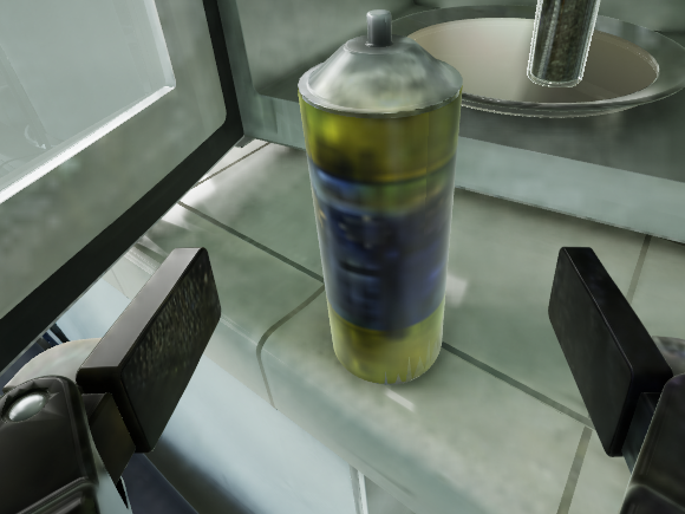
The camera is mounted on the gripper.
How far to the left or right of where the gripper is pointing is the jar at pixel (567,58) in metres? right by 0.125
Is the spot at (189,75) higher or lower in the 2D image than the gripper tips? higher
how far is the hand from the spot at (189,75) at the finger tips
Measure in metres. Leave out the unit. 0.251
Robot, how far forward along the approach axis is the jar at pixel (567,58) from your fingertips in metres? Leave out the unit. 0.239
